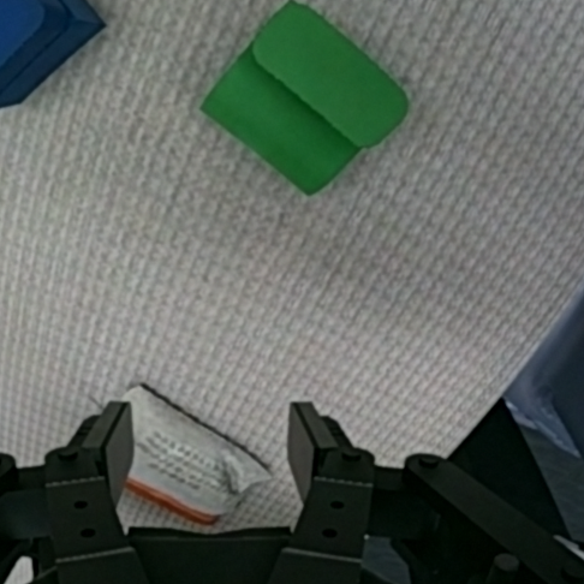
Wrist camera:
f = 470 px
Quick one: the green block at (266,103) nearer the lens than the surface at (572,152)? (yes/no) Yes
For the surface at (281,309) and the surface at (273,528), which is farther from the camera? The surface at (281,309)
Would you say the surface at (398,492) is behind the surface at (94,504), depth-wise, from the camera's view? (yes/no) Yes
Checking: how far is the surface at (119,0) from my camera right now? 18.7 centimetres
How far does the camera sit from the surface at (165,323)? 26.8 centimetres
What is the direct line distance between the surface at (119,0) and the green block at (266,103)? 9.6 centimetres
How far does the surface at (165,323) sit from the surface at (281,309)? 6.9 centimetres
